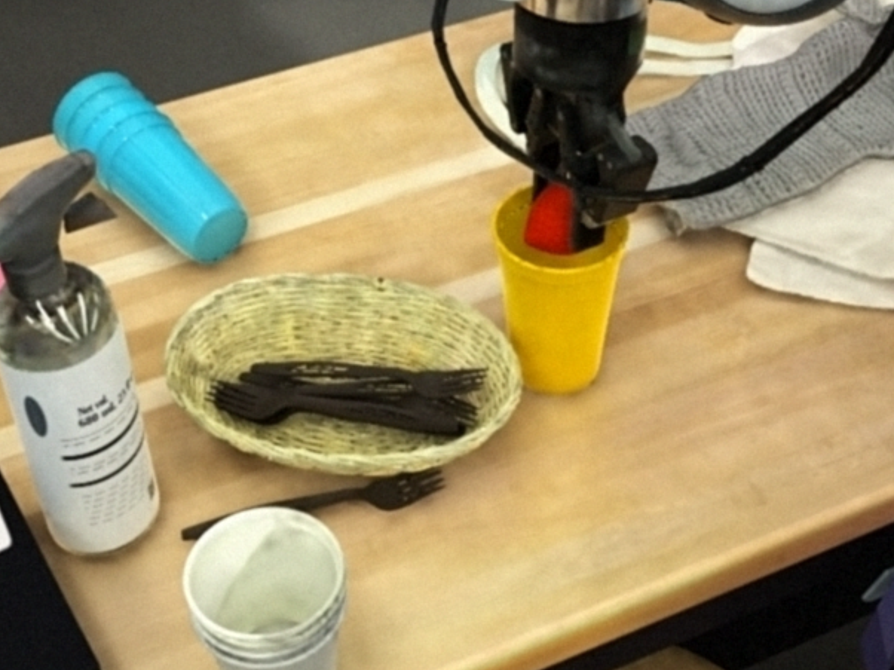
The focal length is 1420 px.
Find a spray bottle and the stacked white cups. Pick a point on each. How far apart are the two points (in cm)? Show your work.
Spray bottle: pixel (80, 444), depth ≈ 79.5 cm
Stacked white cups: pixel (291, 551), depth ≈ 76.2 cm
Offset across the image ≈ 13.1 cm
Depth offset = 79.5 − 76.2 = 3.3 cm
Straight-line distance = √(offset across the image² + depth offset²) = √(13.1² + 3.3²) = 13.5 cm
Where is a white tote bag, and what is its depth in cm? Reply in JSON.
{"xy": [881, 223], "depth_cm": 104.4}
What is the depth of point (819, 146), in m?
1.110
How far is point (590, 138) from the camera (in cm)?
80.8
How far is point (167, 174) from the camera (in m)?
1.053
